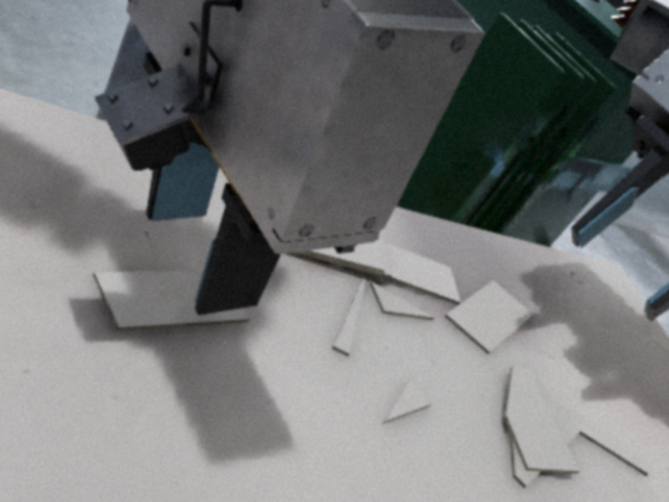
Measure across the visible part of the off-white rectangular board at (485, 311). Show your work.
True span ≈ 3.7 cm
Opposite edges: (470, 296), (509, 336)
Apparent span = sqrt((509 - 470)^2 + (336 - 296)^2) = 56 px
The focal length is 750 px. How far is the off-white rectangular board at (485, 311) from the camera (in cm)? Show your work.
Distance = focal length * true span / apparent span = 750 * 3.7 / 56 = 49.6 cm
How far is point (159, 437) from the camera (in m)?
0.315
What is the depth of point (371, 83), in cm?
20.9
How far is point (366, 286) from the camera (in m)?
0.457
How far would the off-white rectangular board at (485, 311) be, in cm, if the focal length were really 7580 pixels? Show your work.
Distance = focal length * true span / apparent span = 7580 * 3.7 / 56 = 500.8 cm
